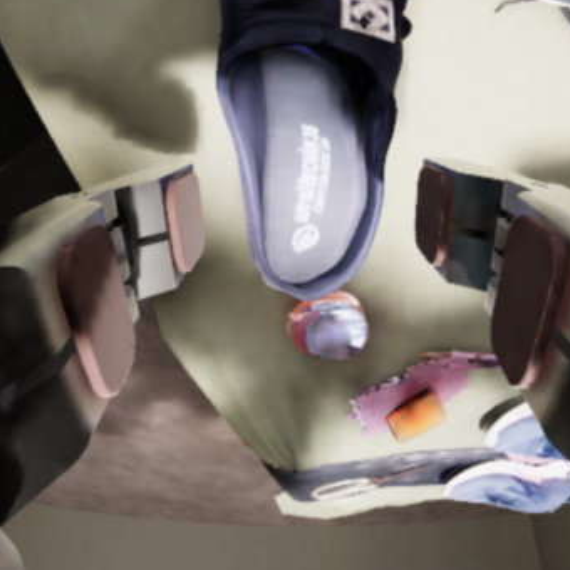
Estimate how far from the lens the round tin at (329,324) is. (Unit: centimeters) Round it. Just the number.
32

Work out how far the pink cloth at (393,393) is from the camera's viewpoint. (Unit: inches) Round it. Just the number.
15

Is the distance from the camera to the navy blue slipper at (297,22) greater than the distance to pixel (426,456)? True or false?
false

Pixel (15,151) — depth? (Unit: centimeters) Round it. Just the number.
38

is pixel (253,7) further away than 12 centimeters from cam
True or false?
true

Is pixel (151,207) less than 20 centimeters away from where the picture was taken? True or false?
true

